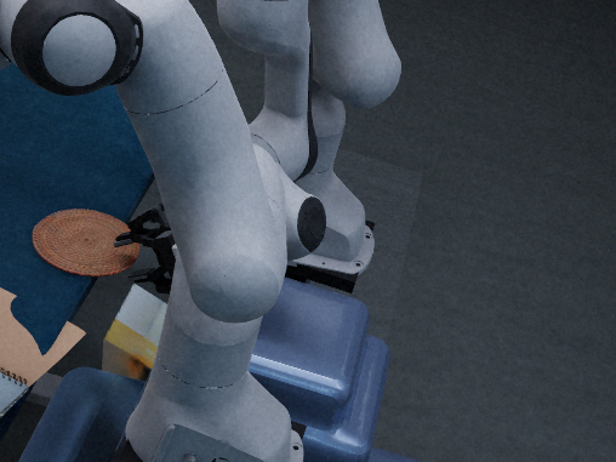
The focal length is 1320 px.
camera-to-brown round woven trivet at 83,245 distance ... 193 cm
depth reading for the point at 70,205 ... 201 cm
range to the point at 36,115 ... 218 cm
